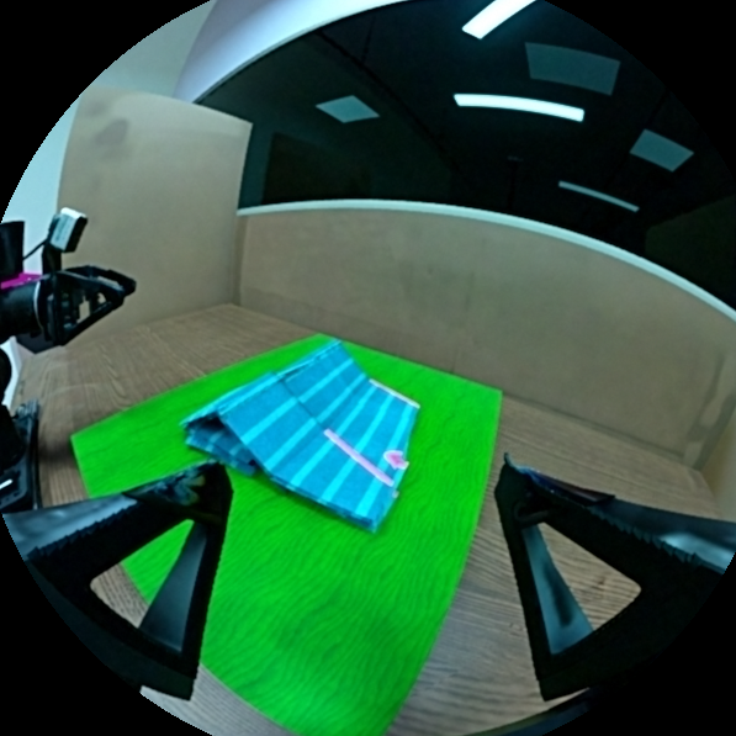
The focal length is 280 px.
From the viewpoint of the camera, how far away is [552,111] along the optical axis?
345 millimetres

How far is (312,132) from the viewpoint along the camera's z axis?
690mm

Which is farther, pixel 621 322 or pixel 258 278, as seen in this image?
pixel 258 278

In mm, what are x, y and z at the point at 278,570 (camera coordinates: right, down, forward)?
(-57, 124, 134)

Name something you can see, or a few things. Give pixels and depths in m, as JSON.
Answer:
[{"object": "striped garment", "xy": [310, 427], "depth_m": 0.241}]

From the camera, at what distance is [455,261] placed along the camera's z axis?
542 millimetres

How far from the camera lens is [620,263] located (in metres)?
0.348

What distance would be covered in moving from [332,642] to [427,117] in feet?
3.029

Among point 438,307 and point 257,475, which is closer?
point 257,475

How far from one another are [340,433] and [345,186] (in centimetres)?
74.2

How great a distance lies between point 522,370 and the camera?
527mm

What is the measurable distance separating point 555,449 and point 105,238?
1.199 meters

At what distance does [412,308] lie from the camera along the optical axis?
2.063 feet

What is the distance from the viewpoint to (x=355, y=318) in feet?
2.371

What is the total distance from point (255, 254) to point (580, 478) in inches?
42.68

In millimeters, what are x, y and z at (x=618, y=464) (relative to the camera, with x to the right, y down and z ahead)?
(470, 183, 350)

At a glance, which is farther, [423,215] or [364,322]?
[364,322]

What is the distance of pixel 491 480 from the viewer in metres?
0.326
